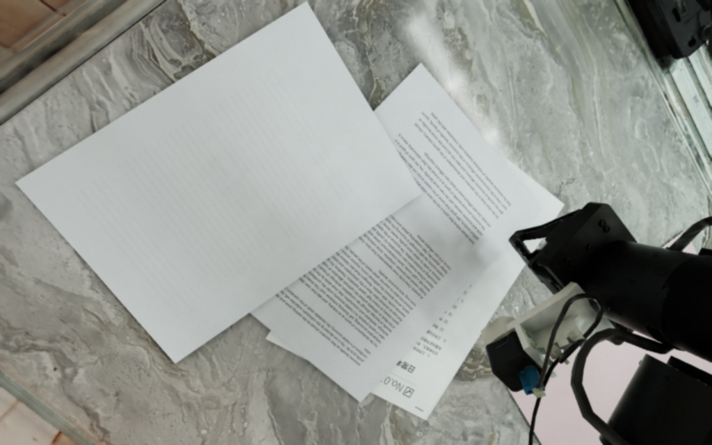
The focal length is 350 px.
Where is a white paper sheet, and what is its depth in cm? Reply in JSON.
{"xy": [254, 152], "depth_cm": 33.1}
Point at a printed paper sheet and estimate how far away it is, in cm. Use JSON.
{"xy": [421, 249], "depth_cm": 37.7}
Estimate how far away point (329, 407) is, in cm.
38.7
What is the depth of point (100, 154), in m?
0.31
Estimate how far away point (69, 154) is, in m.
0.30
